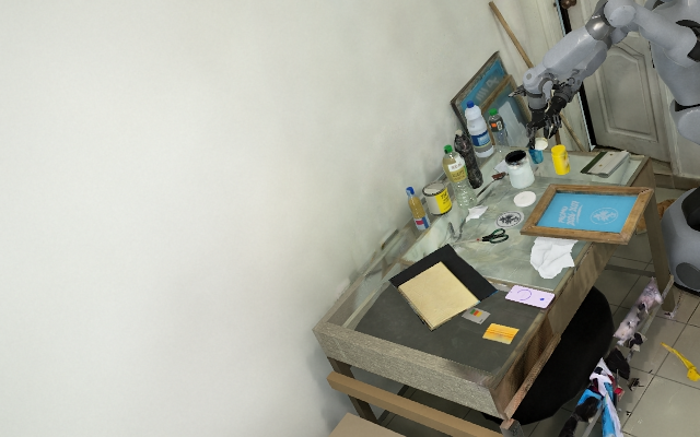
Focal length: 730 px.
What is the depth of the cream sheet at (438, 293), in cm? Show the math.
Actual size ≈ 18.8 cm
Edge pixels: (419, 311), (457, 278)
Size in pixels = √((457 - 419)² + (311 - 278)²) = 50 px
Depth = focal length × actual size / size in pixels = 730 × 18.8 / 50 = 274.5 cm
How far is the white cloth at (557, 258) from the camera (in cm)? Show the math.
Actual size ≈ 14.7 cm
Edge pixels: (531, 256), (573, 260)
Size in pixels = √((573 - 531)² + (260 - 256)²) = 42 px
Depth = focal length × actual size / size in pixels = 730 × 14.7 / 42 = 255.5 cm
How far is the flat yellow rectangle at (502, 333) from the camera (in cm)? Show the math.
Actual size ≈ 10.5 cm
Edge pixels: (485, 330), (515, 337)
Size in pixels = √((515 - 485)² + (337 - 330)²) = 31 px
Depth = focal length × actual size / size in pixels = 730 × 10.5 / 31 = 247.3 cm
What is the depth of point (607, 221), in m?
2.60
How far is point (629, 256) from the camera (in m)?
3.57
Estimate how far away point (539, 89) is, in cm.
259.3
